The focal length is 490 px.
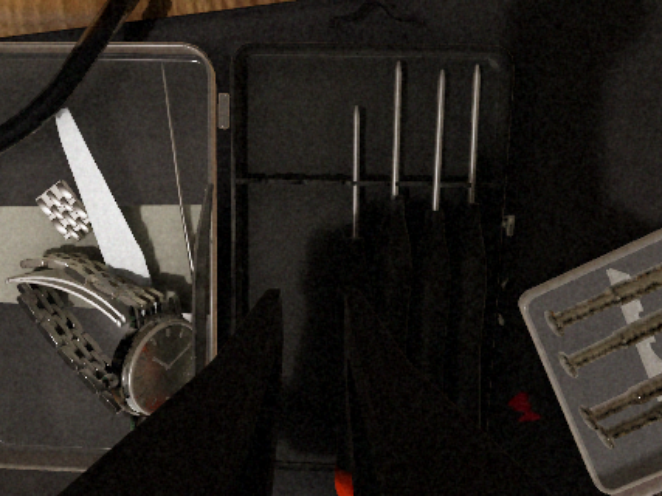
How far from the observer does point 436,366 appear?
0.139 m

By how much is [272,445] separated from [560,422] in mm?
100

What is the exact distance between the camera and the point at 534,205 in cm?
14.4

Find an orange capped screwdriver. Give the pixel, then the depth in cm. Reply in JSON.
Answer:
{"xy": [393, 301], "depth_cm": 13.5}

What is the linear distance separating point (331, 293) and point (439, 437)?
0.088 meters

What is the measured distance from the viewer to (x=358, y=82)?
13.7 centimetres

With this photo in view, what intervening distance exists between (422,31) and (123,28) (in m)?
0.084

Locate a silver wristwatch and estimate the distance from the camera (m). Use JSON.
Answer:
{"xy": [144, 347], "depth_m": 0.126}

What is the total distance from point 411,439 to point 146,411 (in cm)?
9.1

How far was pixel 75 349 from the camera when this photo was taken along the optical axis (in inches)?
5.51

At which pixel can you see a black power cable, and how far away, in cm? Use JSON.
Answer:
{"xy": [56, 87], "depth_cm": 12.1}

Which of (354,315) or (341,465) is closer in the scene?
(354,315)

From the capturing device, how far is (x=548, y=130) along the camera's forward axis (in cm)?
14.1

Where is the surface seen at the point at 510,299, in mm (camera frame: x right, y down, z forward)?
(53, 15, 148)

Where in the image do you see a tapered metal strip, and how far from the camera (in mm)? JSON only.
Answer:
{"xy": [96, 194], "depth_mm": 134}

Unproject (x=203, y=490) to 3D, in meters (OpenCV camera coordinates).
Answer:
(-0.013, 0.025, 0.051)

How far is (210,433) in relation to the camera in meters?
0.060

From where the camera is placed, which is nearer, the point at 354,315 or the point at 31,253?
the point at 354,315

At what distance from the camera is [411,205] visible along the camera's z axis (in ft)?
0.466

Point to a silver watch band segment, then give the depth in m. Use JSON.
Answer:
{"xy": [67, 219], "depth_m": 0.139}

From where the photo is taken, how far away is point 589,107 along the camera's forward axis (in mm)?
140
